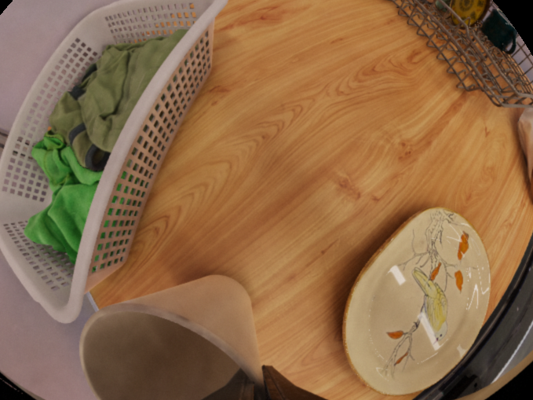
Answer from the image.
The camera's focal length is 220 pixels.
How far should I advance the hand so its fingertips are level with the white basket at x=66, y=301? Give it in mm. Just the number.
42
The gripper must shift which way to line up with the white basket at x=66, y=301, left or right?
left
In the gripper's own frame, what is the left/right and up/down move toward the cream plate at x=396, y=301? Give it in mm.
right by 139 and down by 38
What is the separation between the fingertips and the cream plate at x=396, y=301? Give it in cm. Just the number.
16.5
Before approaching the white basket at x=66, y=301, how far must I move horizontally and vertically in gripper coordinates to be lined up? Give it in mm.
left by 162 and down by 16
